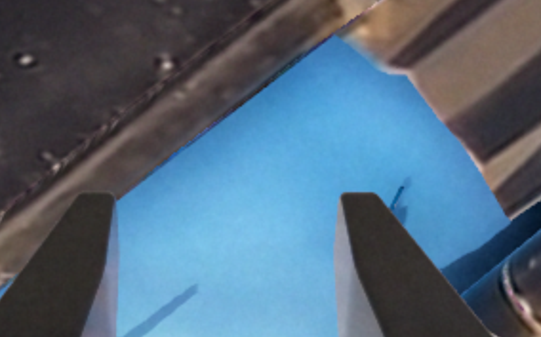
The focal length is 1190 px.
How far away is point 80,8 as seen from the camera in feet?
0.561

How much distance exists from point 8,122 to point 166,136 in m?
0.024

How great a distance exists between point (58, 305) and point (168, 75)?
0.073m

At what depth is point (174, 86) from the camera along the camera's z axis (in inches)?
6.99

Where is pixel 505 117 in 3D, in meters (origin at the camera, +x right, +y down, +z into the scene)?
(0.036, -0.008, 0.185)

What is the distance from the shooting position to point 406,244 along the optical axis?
123 millimetres

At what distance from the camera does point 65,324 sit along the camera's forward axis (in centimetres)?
10.9

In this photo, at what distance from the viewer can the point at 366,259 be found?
120mm

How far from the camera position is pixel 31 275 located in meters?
0.116

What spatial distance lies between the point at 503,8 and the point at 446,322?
0.079 metres

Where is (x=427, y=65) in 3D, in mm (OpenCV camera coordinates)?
(24, -16, 182)

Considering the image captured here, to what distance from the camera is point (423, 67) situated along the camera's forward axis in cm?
18.2

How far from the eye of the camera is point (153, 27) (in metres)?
0.174

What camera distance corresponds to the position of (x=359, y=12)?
0.571 feet

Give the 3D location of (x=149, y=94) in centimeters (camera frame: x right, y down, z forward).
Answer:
(-1.8, -1.1, 18.1)
